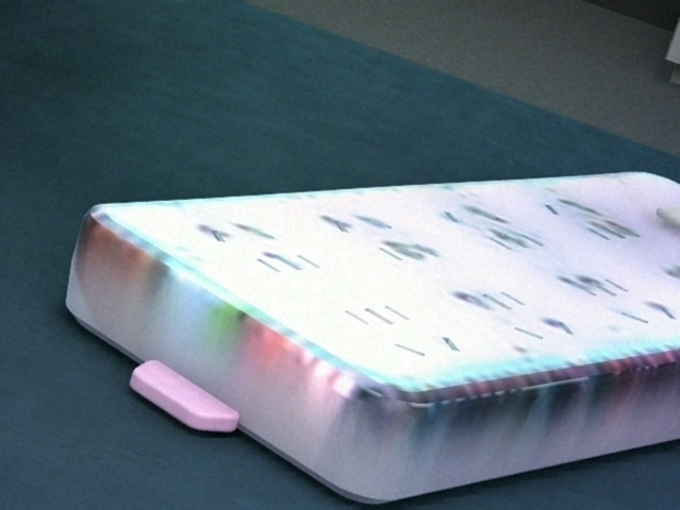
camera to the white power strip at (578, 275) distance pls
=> ~62.9 cm
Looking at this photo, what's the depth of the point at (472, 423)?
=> ~53.7 cm
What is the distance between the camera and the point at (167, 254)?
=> ~55.5 cm
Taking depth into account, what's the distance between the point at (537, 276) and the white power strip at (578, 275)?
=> ~1.5 cm
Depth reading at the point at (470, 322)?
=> ~57.3 cm
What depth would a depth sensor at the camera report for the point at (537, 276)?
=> ~61.8 cm
